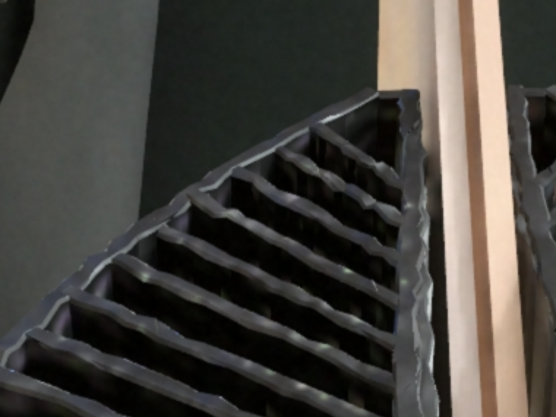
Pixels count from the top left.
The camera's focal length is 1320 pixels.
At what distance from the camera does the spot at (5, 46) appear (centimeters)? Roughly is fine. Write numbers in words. One hundred twenty-three centimetres
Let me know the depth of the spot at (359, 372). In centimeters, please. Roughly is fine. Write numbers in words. Seven centimetres
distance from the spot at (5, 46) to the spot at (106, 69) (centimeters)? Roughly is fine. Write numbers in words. Twenty centimetres
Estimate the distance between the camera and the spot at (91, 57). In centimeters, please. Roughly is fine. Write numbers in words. One hundred thirty-four centimetres
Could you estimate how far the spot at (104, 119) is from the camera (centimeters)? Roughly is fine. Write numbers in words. One hundred forty-two centimetres
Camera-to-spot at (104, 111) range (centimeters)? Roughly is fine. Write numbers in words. One hundred forty-two centimetres
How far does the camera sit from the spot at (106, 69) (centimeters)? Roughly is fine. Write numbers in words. One hundred forty-two centimetres
